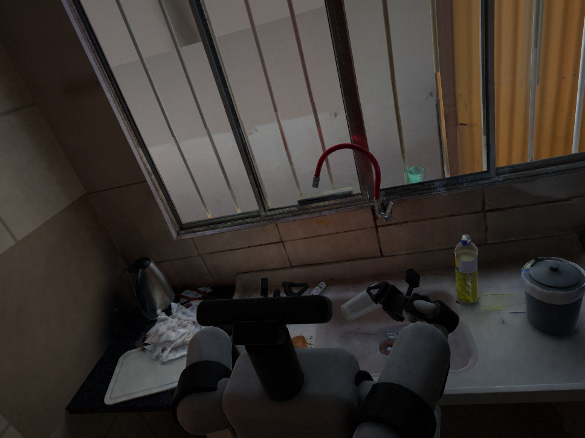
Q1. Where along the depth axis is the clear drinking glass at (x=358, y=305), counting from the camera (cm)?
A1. 111.6 cm.

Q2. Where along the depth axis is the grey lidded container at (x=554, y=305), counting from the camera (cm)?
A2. 91.8 cm.

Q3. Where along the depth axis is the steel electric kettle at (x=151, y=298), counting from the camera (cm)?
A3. 136.7 cm.

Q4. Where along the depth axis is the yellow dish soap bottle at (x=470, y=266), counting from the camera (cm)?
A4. 106.8 cm.

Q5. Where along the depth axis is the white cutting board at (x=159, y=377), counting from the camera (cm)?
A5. 116.1 cm.

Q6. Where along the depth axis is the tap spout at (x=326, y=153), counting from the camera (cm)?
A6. 115.1 cm.

